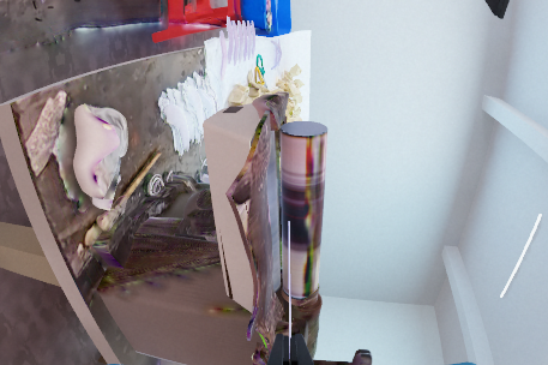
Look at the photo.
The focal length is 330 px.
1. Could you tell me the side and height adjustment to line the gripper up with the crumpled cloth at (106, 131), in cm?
Move 17.7 centimetres left and 16.8 centimetres up to align with the crumpled cloth.
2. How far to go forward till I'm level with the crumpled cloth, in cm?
9.6 centimetres.
